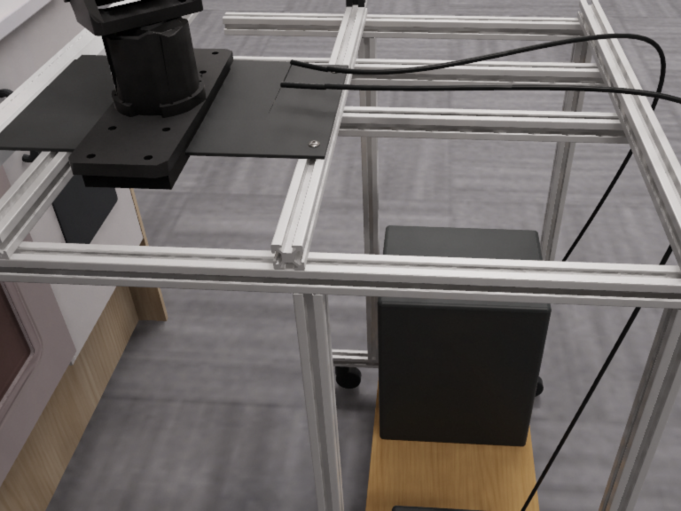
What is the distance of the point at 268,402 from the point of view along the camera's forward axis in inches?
46.17

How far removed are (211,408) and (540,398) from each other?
21.30 inches

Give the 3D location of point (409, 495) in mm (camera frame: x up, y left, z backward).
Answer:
(-315, -90, -923)

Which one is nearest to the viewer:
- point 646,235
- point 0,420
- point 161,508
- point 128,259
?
point 128,259

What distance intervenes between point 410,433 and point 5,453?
0.501 metres

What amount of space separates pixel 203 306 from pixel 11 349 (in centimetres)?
53.6

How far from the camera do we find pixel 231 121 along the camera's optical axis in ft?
1.843

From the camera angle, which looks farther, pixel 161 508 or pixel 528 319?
pixel 161 508

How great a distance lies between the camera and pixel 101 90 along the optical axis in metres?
0.614

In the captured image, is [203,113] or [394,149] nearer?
[203,113]

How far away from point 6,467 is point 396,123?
0.606m

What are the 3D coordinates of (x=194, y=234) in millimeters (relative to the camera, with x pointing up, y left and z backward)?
(45, 315, -1550)

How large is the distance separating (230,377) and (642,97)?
852 millimetres

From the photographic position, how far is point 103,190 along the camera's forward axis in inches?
41.59

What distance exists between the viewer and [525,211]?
1564 millimetres

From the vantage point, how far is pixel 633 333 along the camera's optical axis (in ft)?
4.109

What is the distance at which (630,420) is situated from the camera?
0.523 m

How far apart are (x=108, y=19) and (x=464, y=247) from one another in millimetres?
544

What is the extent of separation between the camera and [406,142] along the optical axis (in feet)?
5.999

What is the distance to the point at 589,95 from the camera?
2.002 meters

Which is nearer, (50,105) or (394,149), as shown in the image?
(50,105)

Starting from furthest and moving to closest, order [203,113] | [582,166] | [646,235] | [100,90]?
[582,166] > [646,235] > [100,90] > [203,113]

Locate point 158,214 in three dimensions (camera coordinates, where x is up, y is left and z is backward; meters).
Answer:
(0.093, 0.410, -1.617)
